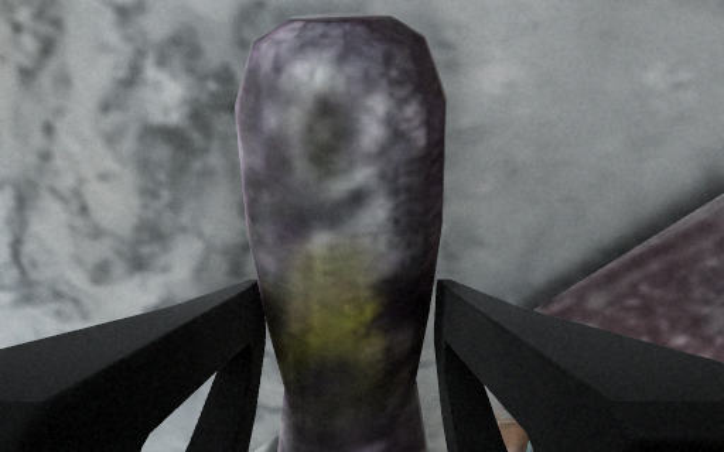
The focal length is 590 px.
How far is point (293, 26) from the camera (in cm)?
8.6
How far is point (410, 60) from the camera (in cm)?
8.7
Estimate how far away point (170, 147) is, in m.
0.142
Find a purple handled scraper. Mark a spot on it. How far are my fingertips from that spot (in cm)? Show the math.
Where the fingertips would meet: pixel (349, 307), depth ≈ 12.0 cm
Purple handled scraper: pixel (340, 180), depth ≈ 9.0 cm
Forward = object depth - fingertip depth = 9.0 - 12.0 = -3.0 cm
Right of the fingertips ≈ -0.1 cm
Down from the fingertips ≈ -2.4 cm
Distance = √(forward² + right² + down²) = √((-3.0)² + (-0.1)² + (-2.4)²) = 3.8 cm
